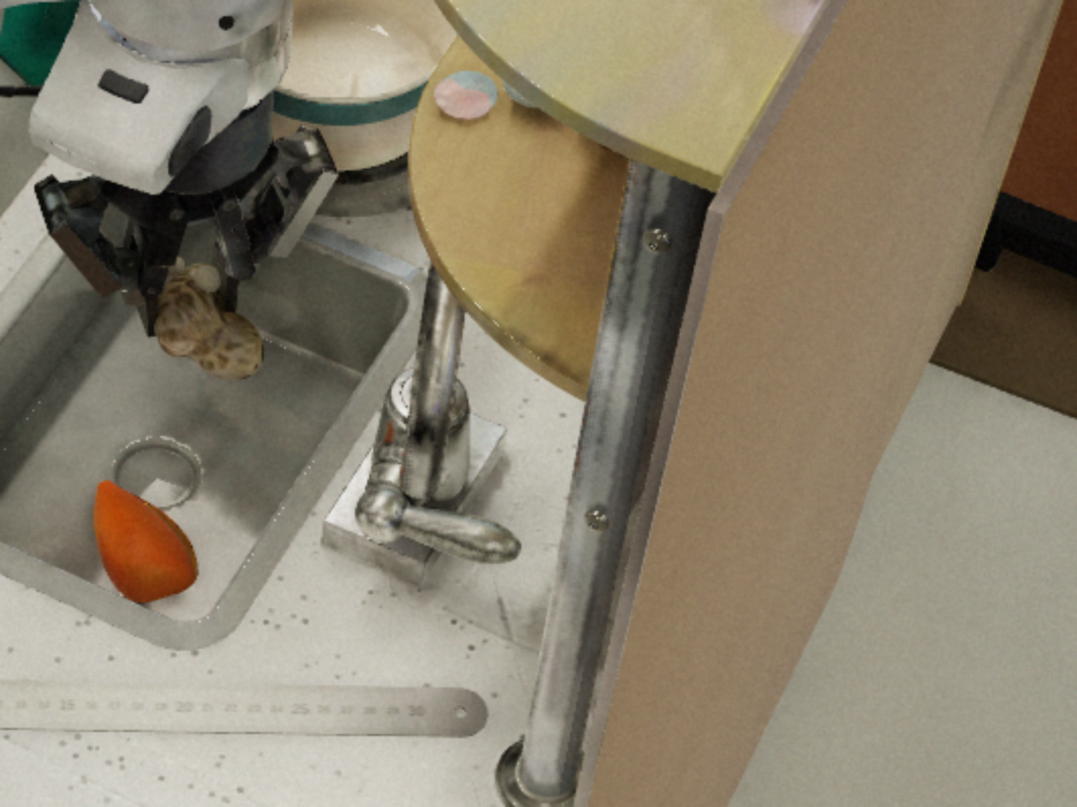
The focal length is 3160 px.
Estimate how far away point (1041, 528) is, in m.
2.177
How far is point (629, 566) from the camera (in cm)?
116.3
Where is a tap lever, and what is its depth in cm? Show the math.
Position in the image: (392, 509)
Opposite edges: (365, 490), (488, 563)
Apparent size = √((488 − 365)² + (563 − 490)²) = 143 px
Real size ≈ 6.4 cm
Distance = focal length × real size / apparent size = 3160 × 6.4 / 143 = 141.4 cm
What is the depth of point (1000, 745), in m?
2.061
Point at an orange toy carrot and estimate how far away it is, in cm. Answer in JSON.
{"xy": [153, 540], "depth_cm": 147.1}
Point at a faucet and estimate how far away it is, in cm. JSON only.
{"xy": [435, 412], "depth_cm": 125.8}
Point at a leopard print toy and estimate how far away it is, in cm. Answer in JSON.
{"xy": [218, 351], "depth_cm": 148.5}
